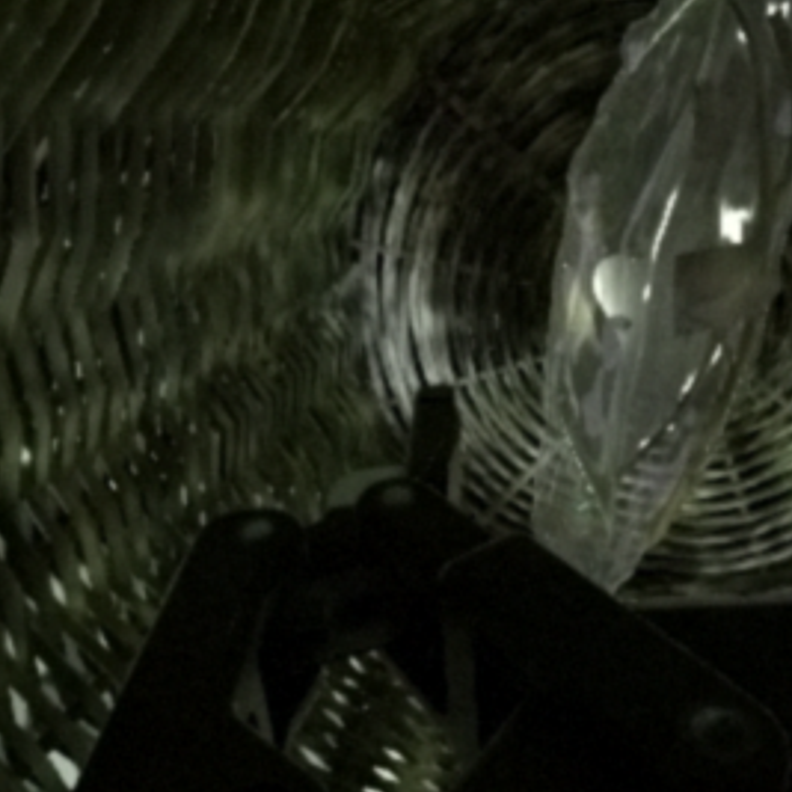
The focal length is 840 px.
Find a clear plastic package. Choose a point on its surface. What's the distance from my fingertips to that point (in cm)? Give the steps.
Where the fingertips would meet: at (639, 400), depth ~ 17.2 cm
Clear plastic package: at (636, 360), depth ~ 18.9 cm
Ahead = object depth - fingertip depth = 18.9 - 17.2 = 1.7 cm
Right of the fingertips ~ 0.3 cm
Down from the fingertips ~ -0.9 cm
Total distance = sqrt(ahead**2 + right**2 + down**2) = sqrt(1.7**2 + 0.3**2 + (-0.9)**2) = 1.9 cm
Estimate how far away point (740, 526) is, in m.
0.26
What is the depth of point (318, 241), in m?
0.21
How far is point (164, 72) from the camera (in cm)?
12.2
